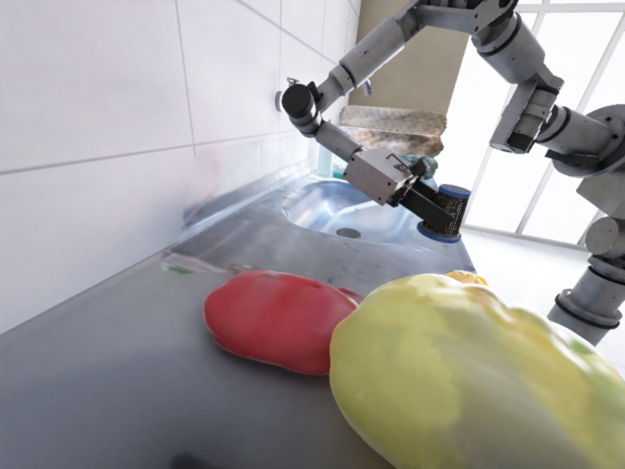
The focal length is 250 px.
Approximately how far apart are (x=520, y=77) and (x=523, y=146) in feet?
0.47

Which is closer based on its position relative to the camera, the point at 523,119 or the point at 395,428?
the point at 395,428

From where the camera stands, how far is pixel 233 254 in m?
0.44

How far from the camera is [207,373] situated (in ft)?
0.81

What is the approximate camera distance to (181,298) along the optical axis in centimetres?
33.5

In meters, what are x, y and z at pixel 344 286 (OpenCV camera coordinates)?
(0.049, 0.079, 0.389)

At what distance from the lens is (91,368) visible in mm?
240

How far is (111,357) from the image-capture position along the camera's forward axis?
25.1 centimetres

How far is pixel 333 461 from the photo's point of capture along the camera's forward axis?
0.631 feet

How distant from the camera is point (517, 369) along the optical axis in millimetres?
145

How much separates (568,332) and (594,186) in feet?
2.52

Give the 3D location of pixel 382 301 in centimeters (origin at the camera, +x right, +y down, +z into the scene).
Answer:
(5.3, 5.0, 19.1)

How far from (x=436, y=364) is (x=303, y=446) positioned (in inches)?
5.19

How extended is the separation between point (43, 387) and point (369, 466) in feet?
0.92

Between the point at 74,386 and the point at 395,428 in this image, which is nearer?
the point at 395,428

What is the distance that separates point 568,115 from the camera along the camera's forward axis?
54.5cm

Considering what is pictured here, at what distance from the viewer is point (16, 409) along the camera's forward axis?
0.672 feet

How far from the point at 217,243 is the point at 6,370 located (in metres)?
0.28

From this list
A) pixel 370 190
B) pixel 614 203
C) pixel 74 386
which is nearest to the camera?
pixel 74 386

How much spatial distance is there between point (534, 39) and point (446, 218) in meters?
0.36

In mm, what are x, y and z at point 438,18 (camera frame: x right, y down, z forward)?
(186, -320, 378)

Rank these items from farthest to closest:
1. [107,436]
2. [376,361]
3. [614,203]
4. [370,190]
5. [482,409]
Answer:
[614,203] → [370,190] → [107,436] → [376,361] → [482,409]

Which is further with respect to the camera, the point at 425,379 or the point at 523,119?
the point at 523,119
